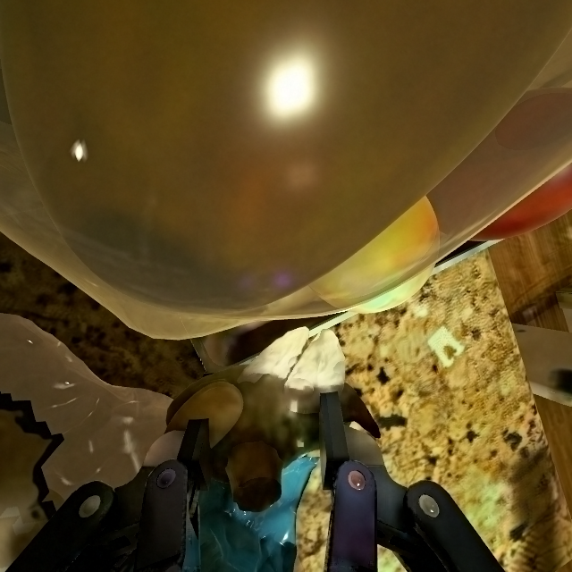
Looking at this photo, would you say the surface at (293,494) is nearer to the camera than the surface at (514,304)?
Yes.

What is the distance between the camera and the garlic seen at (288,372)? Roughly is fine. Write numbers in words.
Eleven centimetres.

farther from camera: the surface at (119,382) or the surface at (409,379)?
The surface at (409,379).

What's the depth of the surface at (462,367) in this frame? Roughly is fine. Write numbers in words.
Twenty-six centimetres.

